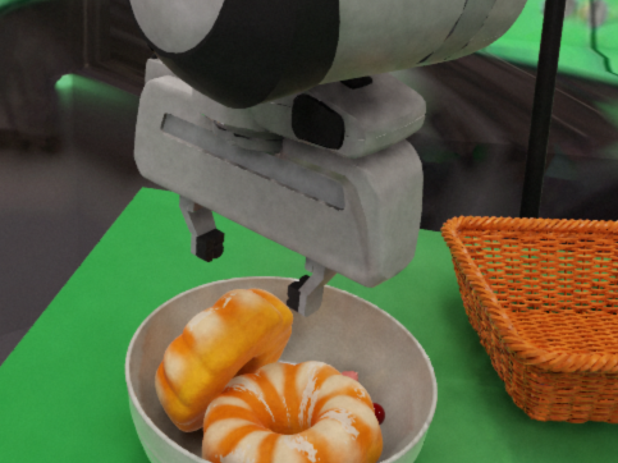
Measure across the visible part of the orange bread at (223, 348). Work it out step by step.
Physical span ≈ 10.4 cm
Endpoints: (161, 404), (280, 300)
Span in pixels = √((280 - 161)² + (404 - 300)²) = 158 px
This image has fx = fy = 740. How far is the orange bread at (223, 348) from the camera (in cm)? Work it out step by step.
Depth = focal length · physical span / span in pixels = 740 · 10.4 / 158 = 48.7 cm
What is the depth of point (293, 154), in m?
0.389
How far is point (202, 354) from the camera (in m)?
0.463
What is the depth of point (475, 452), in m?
0.545
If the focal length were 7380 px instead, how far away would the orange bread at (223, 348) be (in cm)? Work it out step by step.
Depth = focal length · physical span / span in pixels = 7380 · 10.4 / 158 = 485.8 cm
